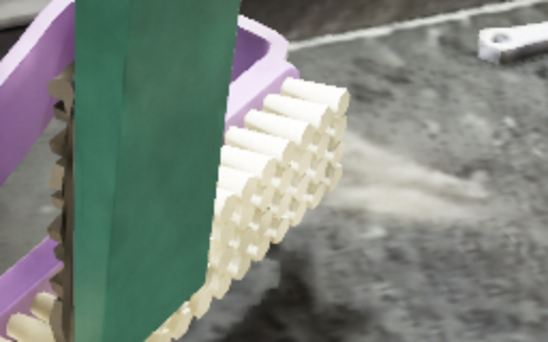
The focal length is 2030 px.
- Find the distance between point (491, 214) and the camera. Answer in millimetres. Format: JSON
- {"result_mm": 354}
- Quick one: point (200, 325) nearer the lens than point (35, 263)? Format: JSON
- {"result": false}
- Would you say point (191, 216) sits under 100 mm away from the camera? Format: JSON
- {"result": false}
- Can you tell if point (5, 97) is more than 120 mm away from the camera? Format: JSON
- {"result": true}
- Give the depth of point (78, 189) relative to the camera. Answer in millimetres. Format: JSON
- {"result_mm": 237}
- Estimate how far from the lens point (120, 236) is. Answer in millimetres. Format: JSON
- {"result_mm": 240}
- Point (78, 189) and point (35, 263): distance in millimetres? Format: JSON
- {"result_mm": 33}
